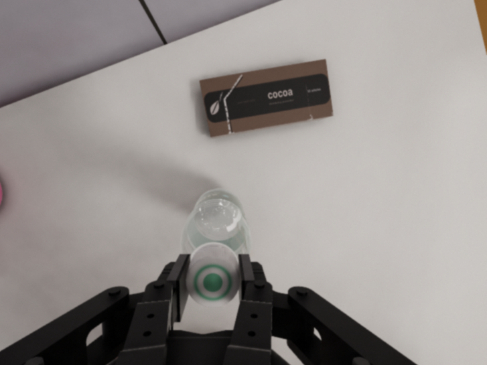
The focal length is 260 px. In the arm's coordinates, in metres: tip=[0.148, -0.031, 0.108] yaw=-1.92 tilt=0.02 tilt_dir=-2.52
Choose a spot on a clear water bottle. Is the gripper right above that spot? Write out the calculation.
Clear water bottle: pixel (208, 214)
Going straight down, the gripper lands at: (219, 212)
Gap right in the image ≈ -0.005 m
Gap up in the image ≈ 0.028 m
Image right, in the arm's axes = (cos(yaw), sin(yaw)) = (cos(-1.92), sin(-1.92)) = (-0.342, -0.940)
Image up, in the arm's axes = (-sin(yaw), cos(yaw)) = (0.940, -0.342)
Move = gap right * image right + gap up * image up = -0.005 * (-0.342, -0.940) + 0.028 * (0.940, -0.342) = (0.028, -0.005) m
New position = tip + move = (0.148, -0.031) + (0.028, -0.005) = (0.176, -0.036) m
Length of the move = sqrt(0.028^2 + (-0.005)^2) = 0.028 m
Lined up (within 0.02 m)? 0.028 >= 0.02, so no
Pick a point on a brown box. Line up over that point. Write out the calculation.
Brown box: pixel (284, 106)
Going straight down, the gripper lands at: (219, 212)
Gap right in the image ≈ 0.078 m
Gap up in the image ≈ 0.126 m
Image right, in the arm's axes = (cos(yaw), sin(yaw)) = (cos(-1.92), sin(-1.92)) = (-0.342, -0.940)
Image up, in the arm's axes = (-sin(yaw), cos(yaw)) = (0.940, -0.342)
Move = gap right * image right + gap up * image up = 0.078 * (-0.342, -0.940) + 0.126 * (0.940, -0.342) = (0.092, -0.116) m
New position = tip + move = (0.148, -0.031) + (0.092, -0.116) = (0.240, -0.147) m
Length of the move = sqrt(0.092^2 + (-0.116)^2) = 0.148 m
Lined up already (within 0.02 m)? 0.148 >= 0.02, so no
